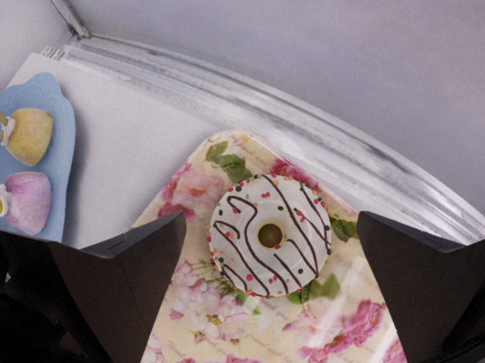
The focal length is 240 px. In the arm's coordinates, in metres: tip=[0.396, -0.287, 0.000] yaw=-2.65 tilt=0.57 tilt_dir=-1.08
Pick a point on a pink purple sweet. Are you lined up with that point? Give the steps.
Pink purple sweet: pixel (21, 194)
Where the gripper would land: (268, 228)
Gap right in the picture: about -0.182 m
Gap up in the picture: about 0.010 m
Picture right, in the arm's axes = (cos(yaw), sin(yaw)) = (cos(-2.65), sin(-2.65)) = (-0.882, -0.472)
Picture up, in the arm's axes = (-sin(yaw), cos(yaw)) = (0.472, -0.882)
Move = gap right * picture right + gap up * picture up = -0.182 * (-0.882, -0.472) + 0.010 * (0.472, -0.882) = (0.165, 0.077) m
Target = tip + move = (0.396, -0.287) + (0.165, 0.077) = (0.561, -0.210) m
Distance to move = sqrt(0.165^2 + 0.077^2) = 0.182 m
Lined up (within 0.02 m)? 0.182 >= 0.02, so no
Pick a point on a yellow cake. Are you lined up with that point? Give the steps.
Yellow cake: pixel (26, 136)
Where the gripper would land: (268, 228)
Gap right in the picture: about -0.199 m
Gap up in the picture: about 0.060 m
Picture right, in the arm's axes = (cos(yaw), sin(yaw)) = (cos(-2.65), sin(-2.65)) = (-0.882, -0.472)
Picture up, in the arm's axes = (-sin(yaw), cos(yaw)) = (0.472, -0.882)
Move = gap right * picture right + gap up * picture up = -0.199 * (-0.882, -0.472) + 0.060 * (0.472, -0.882) = (0.204, 0.041) m
Target = tip + move = (0.396, -0.287) + (0.204, 0.041) = (0.600, -0.246) m
Distance to move = sqrt(0.204^2 + 0.041^2) = 0.208 m
Lined up (within 0.02 m)? 0.208 >= 0.02, so no
